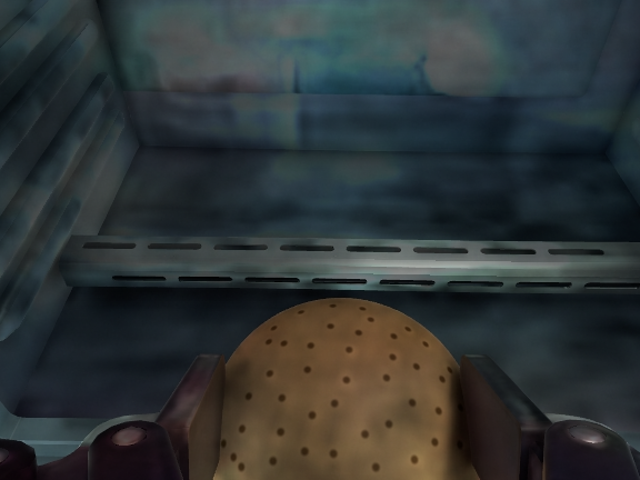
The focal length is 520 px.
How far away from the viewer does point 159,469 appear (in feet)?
0.231

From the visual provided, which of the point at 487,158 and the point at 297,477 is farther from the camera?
the point at 487,158

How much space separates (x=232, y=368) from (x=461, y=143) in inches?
7.36

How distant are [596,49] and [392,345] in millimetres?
185

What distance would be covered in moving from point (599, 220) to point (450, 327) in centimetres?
9.7

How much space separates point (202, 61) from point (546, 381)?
19.3cm

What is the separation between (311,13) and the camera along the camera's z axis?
8.73 inches

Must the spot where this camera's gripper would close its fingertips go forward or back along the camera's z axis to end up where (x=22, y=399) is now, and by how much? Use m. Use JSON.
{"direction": "forward", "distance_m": 0.038}

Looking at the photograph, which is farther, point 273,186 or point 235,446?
point 273,186

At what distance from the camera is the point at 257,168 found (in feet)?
0.848

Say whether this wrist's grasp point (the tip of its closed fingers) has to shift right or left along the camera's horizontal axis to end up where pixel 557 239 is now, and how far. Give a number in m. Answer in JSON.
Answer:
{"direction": "right", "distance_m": 0.096}

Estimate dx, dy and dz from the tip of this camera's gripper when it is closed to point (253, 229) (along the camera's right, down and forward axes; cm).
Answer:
(-3.4, -4.1, 9.7)

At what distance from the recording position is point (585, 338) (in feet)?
0.606

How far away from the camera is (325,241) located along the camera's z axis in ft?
0.644

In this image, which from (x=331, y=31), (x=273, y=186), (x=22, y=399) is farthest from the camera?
(x=273, y=186)

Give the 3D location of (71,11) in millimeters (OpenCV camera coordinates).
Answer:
(-95, -87, 198)

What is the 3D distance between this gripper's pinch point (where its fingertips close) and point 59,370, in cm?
10.5

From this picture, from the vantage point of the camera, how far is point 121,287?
0.203 m

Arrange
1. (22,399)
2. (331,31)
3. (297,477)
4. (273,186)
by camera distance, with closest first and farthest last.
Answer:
(297,477)
(22,399)
(331,31)
(273,186)

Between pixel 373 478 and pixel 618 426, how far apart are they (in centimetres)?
9.7

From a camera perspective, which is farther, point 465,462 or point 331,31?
point 331,31

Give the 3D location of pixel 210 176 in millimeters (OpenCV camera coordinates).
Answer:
(-54, -31, 253)

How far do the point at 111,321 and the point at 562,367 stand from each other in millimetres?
160

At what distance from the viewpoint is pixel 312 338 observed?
0.406ft

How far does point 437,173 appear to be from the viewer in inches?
10.10

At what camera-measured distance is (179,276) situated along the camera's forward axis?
19.1 cm

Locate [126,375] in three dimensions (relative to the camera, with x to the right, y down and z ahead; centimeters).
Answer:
(-6.5, 4.5, 17.4)
